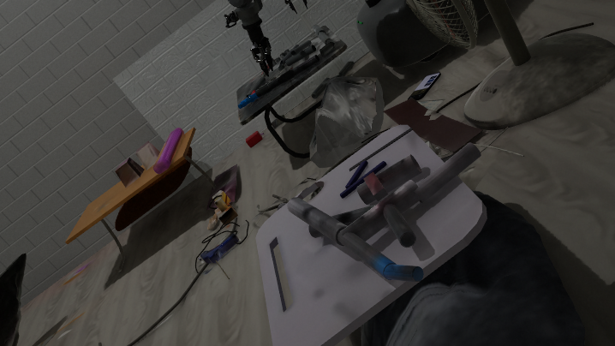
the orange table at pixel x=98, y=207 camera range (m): 3.0
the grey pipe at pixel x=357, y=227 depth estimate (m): 1.2
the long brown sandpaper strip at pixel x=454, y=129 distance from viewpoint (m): 2.1
